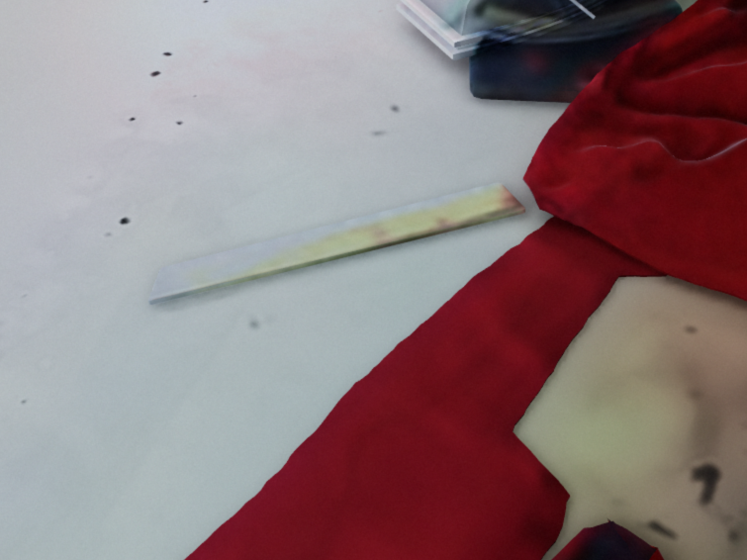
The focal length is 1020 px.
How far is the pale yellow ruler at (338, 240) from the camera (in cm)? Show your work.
Actual span ≈ 25.9 cm
Endpoints: (153, 287), (514, 196)
Span in the image = √((514 - 153)² + (287 - 196)²) = 372 px
Depth = focal length · actual span / span in the image = 1020 · 25.9 / 372 = 71.0 cm
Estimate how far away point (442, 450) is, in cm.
56.4
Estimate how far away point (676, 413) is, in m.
0.591
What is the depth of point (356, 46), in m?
0.896
